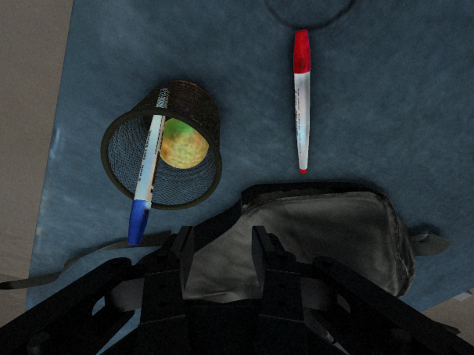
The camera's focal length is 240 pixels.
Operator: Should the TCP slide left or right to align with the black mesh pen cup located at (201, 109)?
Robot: Left.
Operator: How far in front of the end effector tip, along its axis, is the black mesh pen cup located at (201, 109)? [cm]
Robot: 5.9 cm.
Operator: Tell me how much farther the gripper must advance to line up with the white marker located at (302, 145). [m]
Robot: 0.120 m.
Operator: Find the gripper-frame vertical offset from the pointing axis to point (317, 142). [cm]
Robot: Up: 5.8 cm.
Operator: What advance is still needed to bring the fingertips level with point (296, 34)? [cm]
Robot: 7.8 cm.
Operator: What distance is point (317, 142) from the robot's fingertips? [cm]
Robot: 17.9 cm.
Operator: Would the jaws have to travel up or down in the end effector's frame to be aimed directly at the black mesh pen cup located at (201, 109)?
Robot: Up.
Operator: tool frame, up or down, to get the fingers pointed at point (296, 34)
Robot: Up.
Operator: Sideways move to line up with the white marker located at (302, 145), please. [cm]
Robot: Right: 8.5 cm.
